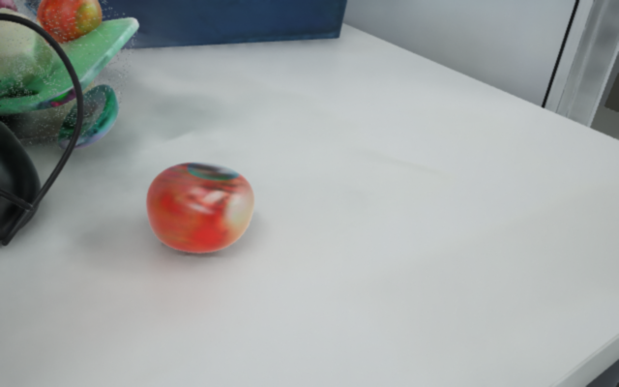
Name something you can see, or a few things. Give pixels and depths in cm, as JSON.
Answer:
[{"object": "red toy tomato", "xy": [222, 217], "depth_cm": 31.6}]

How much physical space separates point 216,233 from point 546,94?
0.579 meters

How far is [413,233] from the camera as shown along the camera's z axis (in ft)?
1.315

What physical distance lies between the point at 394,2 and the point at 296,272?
0.643 metres

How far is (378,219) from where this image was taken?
41.1cm

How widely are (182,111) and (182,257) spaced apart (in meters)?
0.217

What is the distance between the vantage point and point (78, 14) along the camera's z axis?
17.37 inches

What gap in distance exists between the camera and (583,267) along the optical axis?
1.295ft

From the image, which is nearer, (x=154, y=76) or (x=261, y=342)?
(x=261, y=342)

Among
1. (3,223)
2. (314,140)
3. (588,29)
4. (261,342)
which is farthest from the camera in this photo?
(588,29)

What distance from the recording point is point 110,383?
0.839 feet

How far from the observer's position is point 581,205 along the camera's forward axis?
18.75 inches

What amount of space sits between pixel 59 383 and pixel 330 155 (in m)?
0.291

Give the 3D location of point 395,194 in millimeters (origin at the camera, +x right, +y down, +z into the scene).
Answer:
(65, 1, 445)

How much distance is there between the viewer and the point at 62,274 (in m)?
0.313

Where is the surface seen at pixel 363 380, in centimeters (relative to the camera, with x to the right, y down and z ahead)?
(2.5, 8.8, 27.9)

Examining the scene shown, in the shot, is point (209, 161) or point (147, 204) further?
point (209, 161)

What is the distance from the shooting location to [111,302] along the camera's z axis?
0.300 meters
